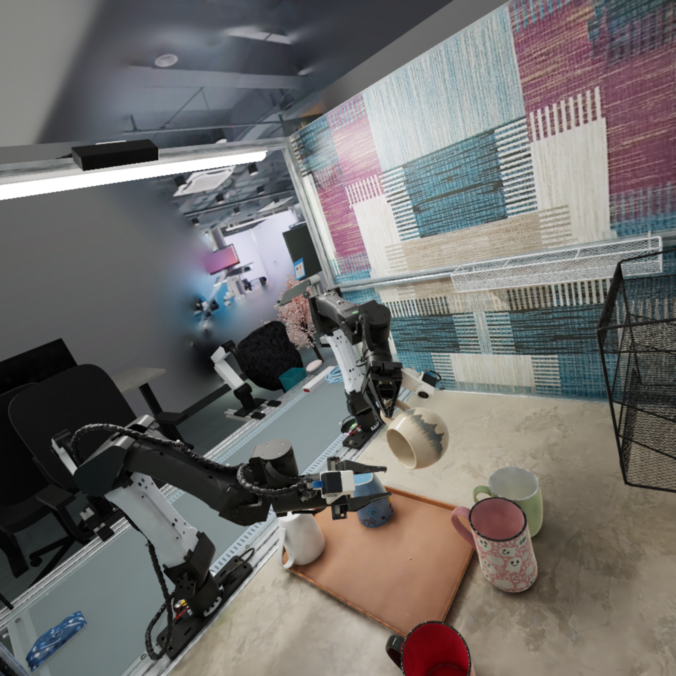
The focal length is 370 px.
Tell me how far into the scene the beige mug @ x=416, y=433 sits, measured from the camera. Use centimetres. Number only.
62

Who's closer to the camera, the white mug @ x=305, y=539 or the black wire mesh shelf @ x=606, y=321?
black wire mesh shelf

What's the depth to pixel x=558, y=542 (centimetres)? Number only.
65

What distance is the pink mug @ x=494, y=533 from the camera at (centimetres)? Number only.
66

